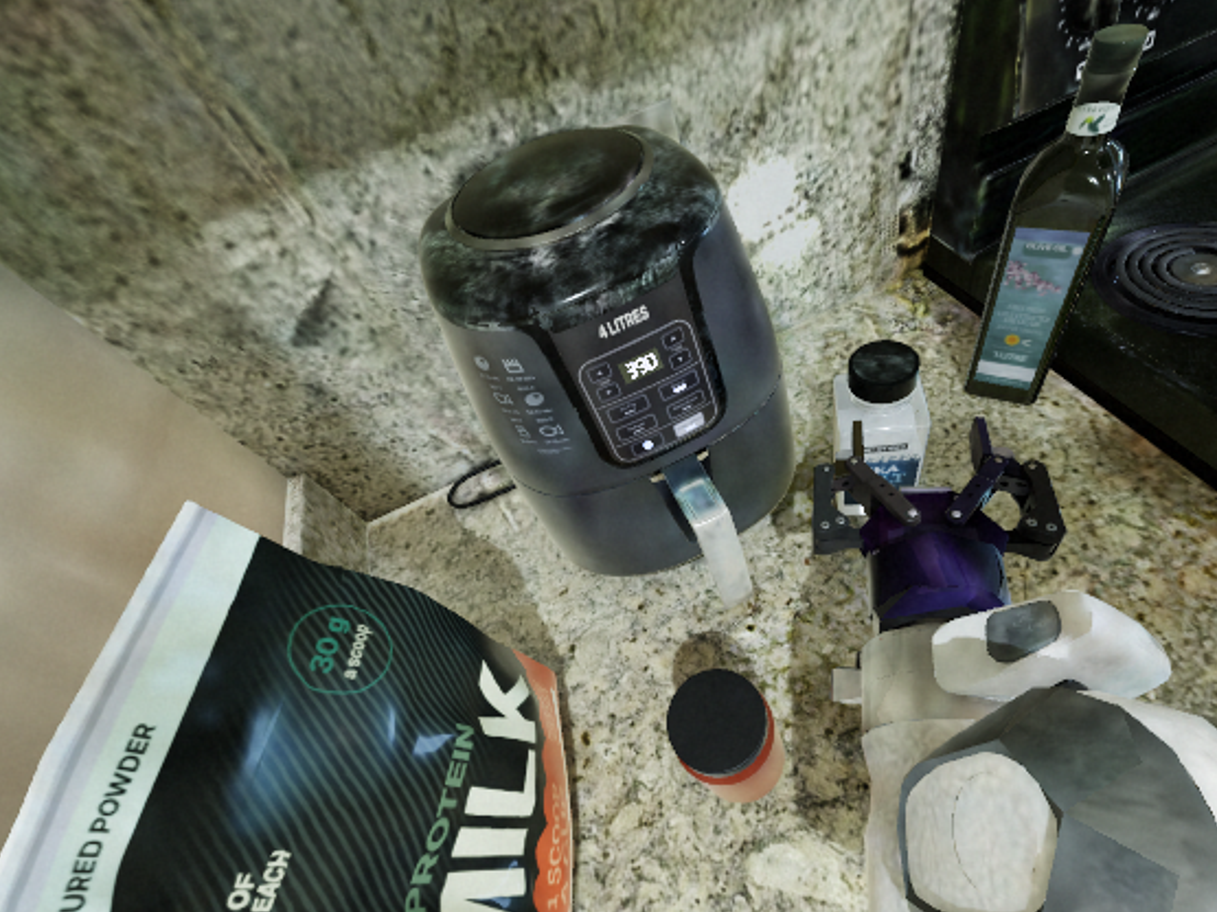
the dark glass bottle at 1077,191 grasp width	8 centimetres
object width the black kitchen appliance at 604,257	21 centimetres
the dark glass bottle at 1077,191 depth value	42 centimetres
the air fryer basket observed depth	40 centimetres
